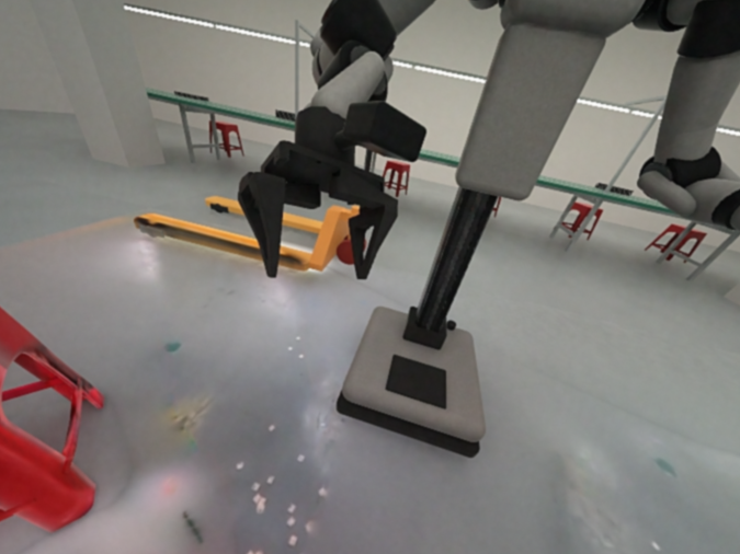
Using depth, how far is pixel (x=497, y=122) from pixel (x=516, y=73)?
8cm

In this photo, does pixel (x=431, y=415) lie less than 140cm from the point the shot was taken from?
Yep

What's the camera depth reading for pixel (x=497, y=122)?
48cm

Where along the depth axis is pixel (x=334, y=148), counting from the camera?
21cm

